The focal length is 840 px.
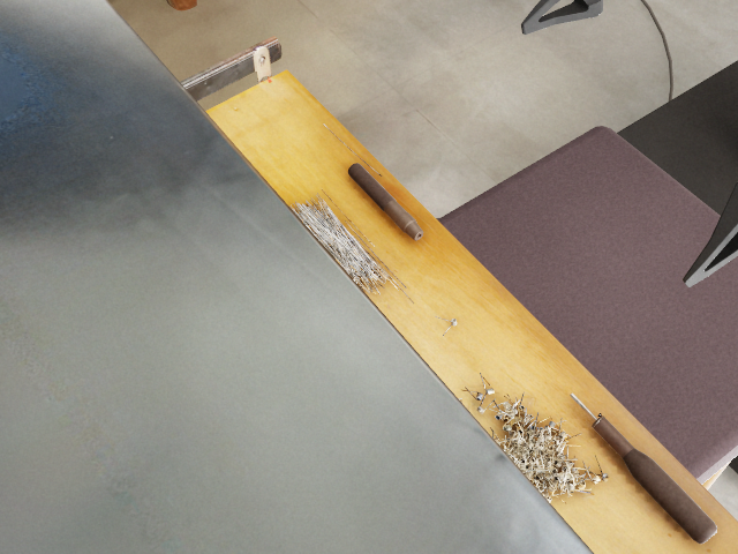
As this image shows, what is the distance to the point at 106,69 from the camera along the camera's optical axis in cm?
60.4

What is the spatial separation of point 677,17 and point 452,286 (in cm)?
153.3

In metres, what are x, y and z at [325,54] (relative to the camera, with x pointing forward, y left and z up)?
(1.832, 0.095, 0.484)

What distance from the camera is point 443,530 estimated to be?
41.6 centimetres

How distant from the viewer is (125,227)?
52.1 centimetres

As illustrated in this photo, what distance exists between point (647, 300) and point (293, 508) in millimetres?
563

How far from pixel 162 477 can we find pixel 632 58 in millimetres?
1666

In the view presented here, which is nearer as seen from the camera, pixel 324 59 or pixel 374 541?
pixel 374 541

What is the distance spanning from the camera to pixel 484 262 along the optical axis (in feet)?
2.94

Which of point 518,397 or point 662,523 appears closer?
point 662,523

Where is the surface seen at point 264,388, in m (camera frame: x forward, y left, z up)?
(0.459, 0.057, -0.061)

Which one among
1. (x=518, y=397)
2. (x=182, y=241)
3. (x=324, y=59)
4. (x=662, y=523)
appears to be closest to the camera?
(x=182, y=241)

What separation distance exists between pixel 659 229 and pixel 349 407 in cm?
58.7

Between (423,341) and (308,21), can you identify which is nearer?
(423,341)

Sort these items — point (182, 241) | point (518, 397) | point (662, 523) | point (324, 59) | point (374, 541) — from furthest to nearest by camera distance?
point (324, 59) → point (518, 397) → point (662, 523) → point (182, 241) → point (374, 541)

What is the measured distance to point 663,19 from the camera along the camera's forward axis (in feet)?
6.29

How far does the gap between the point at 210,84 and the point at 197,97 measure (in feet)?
0.05

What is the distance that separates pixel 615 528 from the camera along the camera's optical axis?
0.55m

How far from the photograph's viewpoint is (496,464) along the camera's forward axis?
43.6 cm

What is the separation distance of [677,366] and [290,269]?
484 mm

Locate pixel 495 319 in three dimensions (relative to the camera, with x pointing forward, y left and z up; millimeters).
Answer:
(636, -95, -32)

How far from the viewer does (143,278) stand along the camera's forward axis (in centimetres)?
49.9

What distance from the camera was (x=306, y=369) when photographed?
46.6 centimetres
